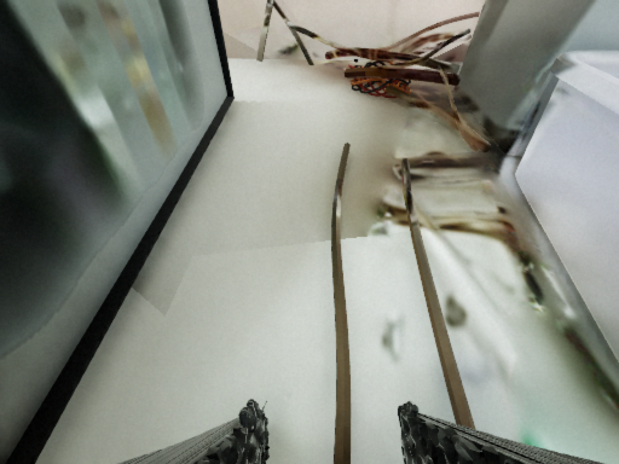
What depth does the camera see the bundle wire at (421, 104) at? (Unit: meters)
approx. 0.237 m
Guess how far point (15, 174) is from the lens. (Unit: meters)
approx. 0.069 m
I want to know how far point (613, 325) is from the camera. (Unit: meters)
approx. 0.089 m
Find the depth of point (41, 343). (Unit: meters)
approx. 0.075 m
